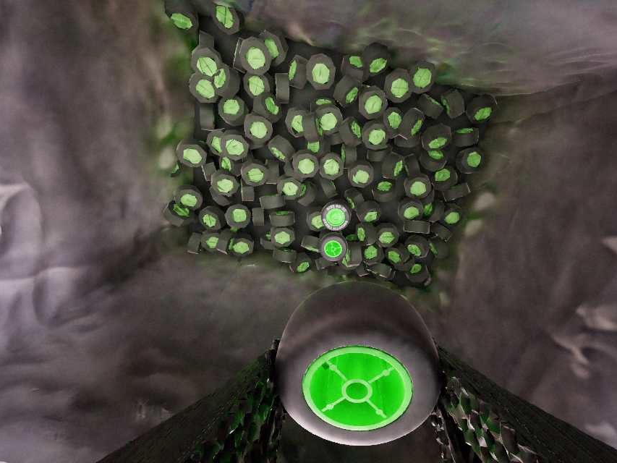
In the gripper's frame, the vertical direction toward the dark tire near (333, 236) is down.
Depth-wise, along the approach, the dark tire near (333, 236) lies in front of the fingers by 34.1 cm.
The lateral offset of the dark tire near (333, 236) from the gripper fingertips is 2.3 cm left.
